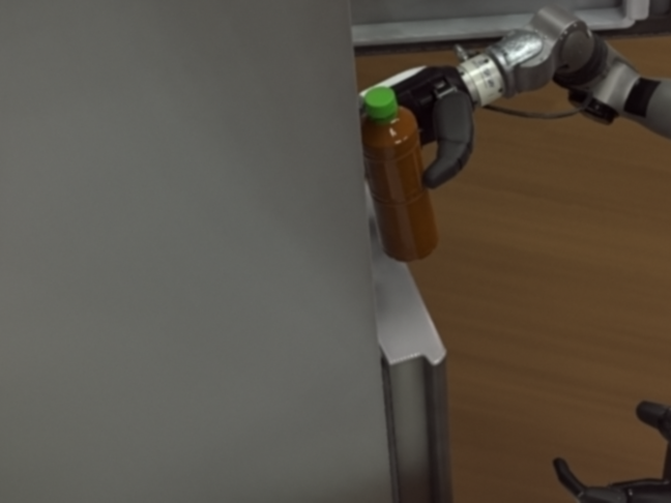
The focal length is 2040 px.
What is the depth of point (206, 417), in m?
2.047
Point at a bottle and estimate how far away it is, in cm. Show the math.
Location: (402, 186)
Edge pixels: (368, 190), (421, 180)
Size in the image = sqrt((421 - 368)^2 + (190 - 180)^2) = 54 px
Physical size ≈ 5.5 cm
Distance = focal length * physical size / size in the image = 2040 * 5.5 / 54 = 207.8 cm
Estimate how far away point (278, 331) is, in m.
1.999
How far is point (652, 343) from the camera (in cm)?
342.5
